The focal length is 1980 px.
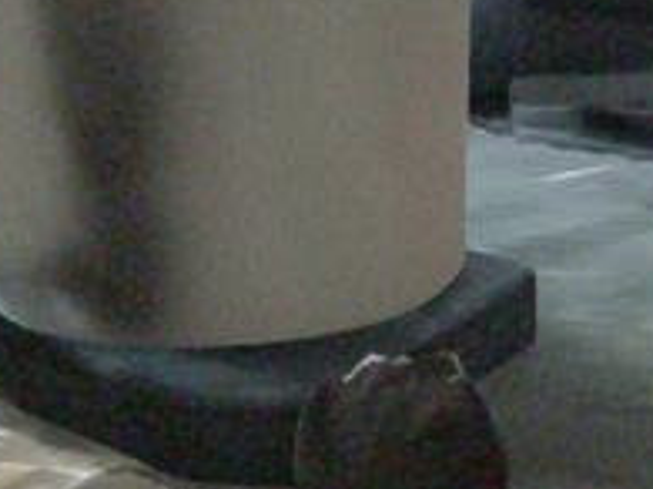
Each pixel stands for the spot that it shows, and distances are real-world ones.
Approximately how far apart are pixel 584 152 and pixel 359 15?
8.46 inches

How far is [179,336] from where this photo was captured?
0.997 feet

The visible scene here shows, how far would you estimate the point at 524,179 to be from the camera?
47.4 centimetres

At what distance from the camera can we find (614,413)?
310 mm

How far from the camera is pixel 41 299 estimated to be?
310 mm

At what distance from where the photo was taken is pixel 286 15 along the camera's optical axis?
0.953 ft

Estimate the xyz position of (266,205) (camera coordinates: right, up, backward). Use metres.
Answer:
(-0.009, 0.006, -0.298)

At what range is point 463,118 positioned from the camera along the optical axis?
1.069 ft

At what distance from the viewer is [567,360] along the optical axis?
1.108 feet

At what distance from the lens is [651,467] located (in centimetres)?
28.7

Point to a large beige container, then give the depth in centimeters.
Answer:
(215,112), 29.3 centimeters

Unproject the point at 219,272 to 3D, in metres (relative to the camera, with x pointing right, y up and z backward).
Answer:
(-0.016, -0.004, -0.300)
